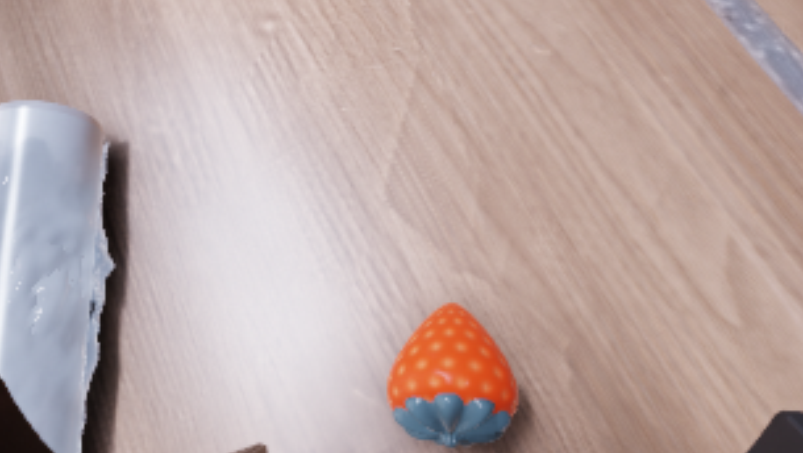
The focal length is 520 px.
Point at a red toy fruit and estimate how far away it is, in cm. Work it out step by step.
Position in the image: (462, 364)
Edge pixels: (407, 342), (501, 436)
Size in the image = √((501 − 407)² + (436 − 342)²) = 133 px
Actual size ≈ 4.6 cm
Depth = focal length × actual size ÷ size in the image = 520 × 4.6 ÷ 133 = 18.0 cm
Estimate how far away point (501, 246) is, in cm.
22.9
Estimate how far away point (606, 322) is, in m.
0.218
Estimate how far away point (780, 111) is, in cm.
24.9
